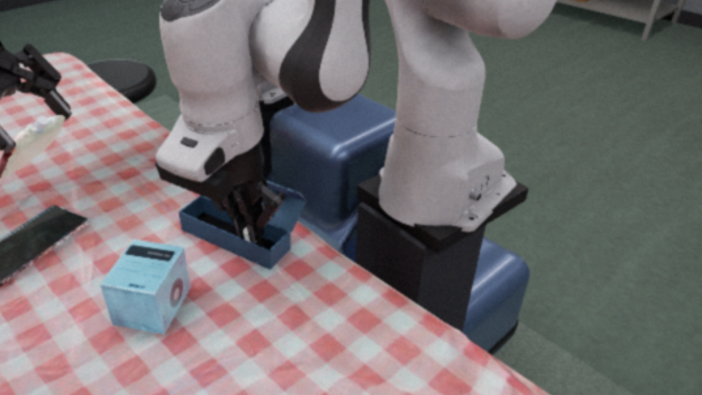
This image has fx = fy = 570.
**Question:** Tell me the distance from the camera to the light blue speaker box seen at (x=141, y=268).
**Answer:** 0.657 metres or so.

**Question:** Say the depth of the spot at (x=105, y=267).
**Answer:** The spot at (x=105, y=267) sits about 0.757 metres away.

**Question:** Which has the lower depth value, the spot at (x=377, y=352) or the spot at (x=41, y=186)?
**Answer:** The spot at (x=377, y=352) is closest.

